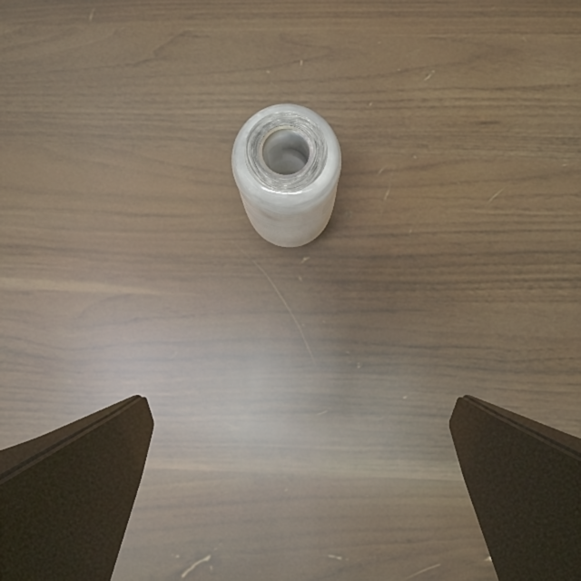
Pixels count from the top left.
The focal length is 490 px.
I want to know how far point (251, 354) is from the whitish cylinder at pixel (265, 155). ~13.0 centimeters
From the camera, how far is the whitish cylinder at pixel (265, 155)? ~22.5 centimeters
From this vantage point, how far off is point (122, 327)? ~30.9 centimeters
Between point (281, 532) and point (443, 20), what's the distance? ~34.0 centimeters
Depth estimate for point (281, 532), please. ~29.7 centimeters
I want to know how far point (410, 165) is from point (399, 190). ~1.7 centimeters
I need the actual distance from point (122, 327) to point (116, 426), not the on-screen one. ~22.5 centimeters
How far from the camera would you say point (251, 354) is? ~30.6 centimeters
